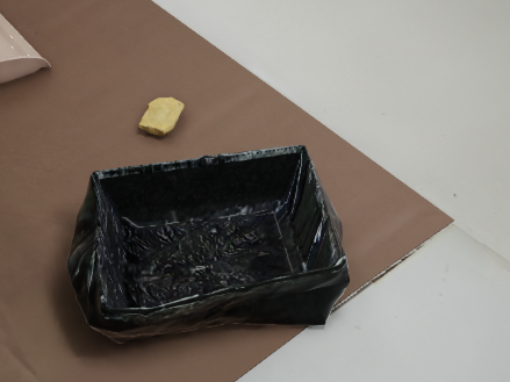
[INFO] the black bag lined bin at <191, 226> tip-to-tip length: 1.3 feet.
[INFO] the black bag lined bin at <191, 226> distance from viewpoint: 8.0 feet.
